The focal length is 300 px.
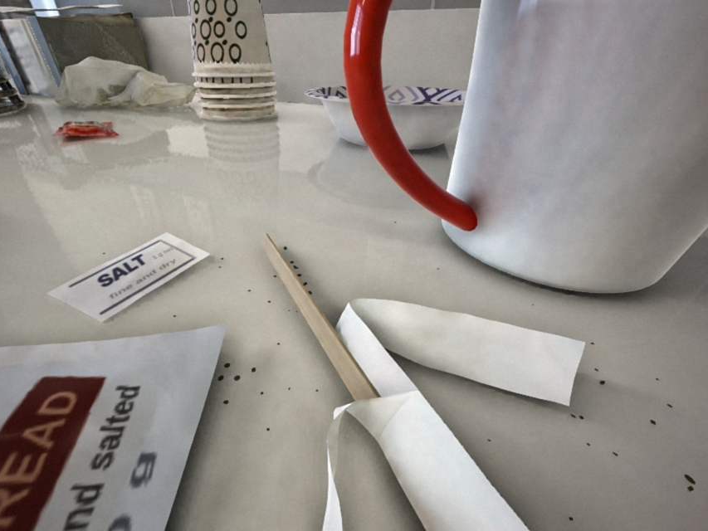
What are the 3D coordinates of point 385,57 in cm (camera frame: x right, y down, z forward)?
(3.7, -26.7, 39.6)

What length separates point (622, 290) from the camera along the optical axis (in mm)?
98

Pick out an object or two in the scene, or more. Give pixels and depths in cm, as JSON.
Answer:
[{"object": "wooden stirrer", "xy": [323, 327], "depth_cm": 7.0}, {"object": "salt packet", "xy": [142, 265], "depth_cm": 9.3}, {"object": "red packet", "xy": [91, 129], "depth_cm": 24.3}, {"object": "torn white paper wrapper", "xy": [525, 363], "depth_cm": 6.4}, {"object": "crumpled plastic bag", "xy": [112, 91], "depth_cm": 37.1}]

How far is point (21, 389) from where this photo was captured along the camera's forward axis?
5.1cm

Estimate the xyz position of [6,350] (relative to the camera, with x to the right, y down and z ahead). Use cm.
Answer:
(-7.5, 1.8, 5.9)

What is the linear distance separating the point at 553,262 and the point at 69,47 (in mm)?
624

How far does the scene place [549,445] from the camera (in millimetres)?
61

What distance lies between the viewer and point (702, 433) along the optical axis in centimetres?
6.7

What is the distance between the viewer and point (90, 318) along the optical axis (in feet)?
0.253

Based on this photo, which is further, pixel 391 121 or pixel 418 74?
pixel 418 74

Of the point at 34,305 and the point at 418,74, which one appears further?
the point at 418,74

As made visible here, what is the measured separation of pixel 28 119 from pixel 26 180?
23.7 cm

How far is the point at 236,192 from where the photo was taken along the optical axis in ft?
0.510

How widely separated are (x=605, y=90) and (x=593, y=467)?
0.251ft

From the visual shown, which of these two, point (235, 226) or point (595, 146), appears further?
point (235, 226)

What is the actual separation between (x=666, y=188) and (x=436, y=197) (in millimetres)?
51

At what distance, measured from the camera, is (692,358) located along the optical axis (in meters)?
0.083

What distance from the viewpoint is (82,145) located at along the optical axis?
0.217 m
